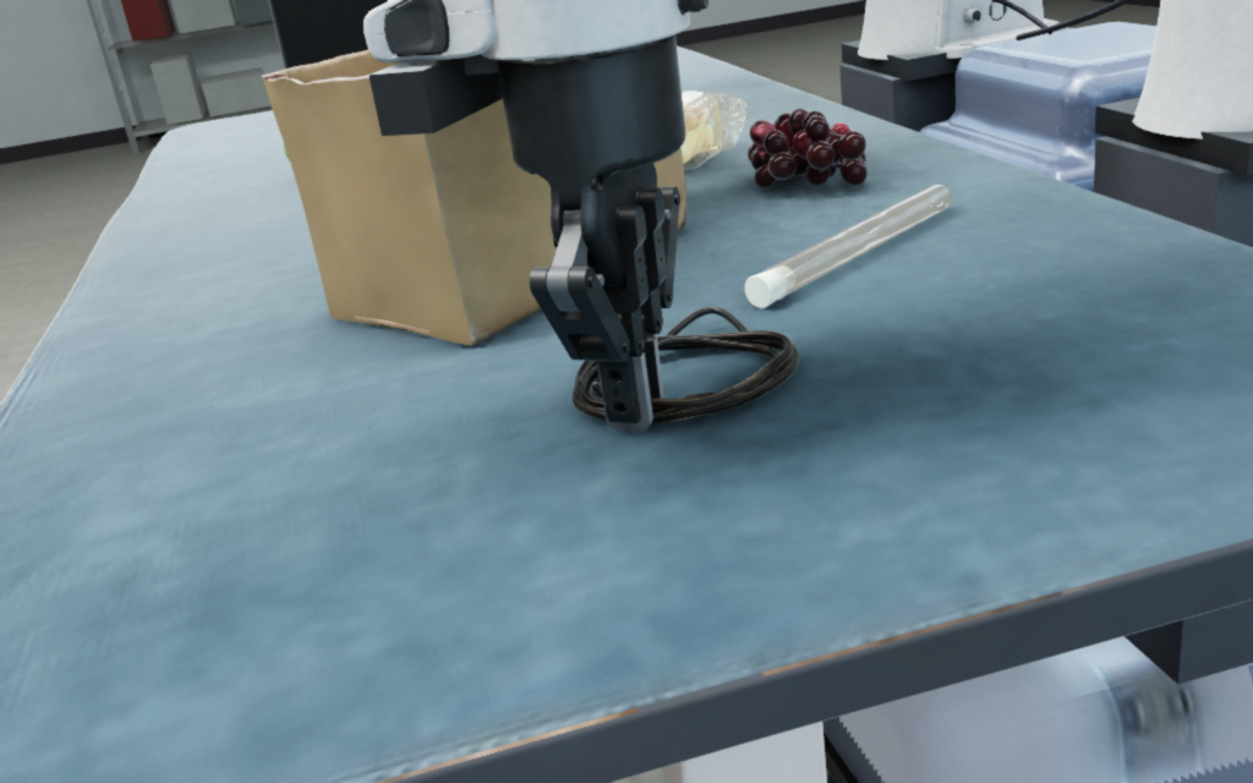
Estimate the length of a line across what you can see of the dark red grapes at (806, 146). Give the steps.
Physical size ≈ 5.1 cm
Edge pixels: (806, 111), (807, 180)
Size in the image = √((807 - 806)² + (180 - 111)²) = 69 px
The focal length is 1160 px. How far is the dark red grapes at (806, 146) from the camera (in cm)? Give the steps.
Depth = focal length × physical size / size in the image = 1160 × 5.1 / 69 = 85.7 cm
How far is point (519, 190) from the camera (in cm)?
68.4
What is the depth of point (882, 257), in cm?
72.2
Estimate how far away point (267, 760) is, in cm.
36.4
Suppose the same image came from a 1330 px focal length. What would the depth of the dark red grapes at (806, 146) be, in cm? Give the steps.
Depth = focal length × physical size / size in the image = 1330 × 5.1 / 69 = 98.3 cm
